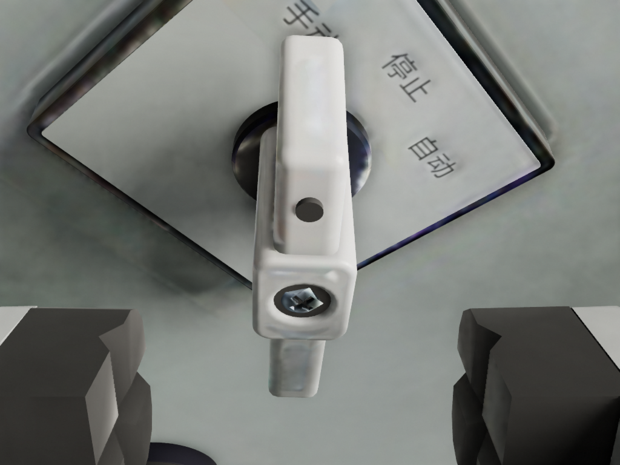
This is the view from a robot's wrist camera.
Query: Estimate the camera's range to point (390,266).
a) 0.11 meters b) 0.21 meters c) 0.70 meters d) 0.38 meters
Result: a
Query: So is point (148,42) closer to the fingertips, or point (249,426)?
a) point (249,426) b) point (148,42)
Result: b
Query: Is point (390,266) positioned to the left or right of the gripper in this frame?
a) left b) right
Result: b
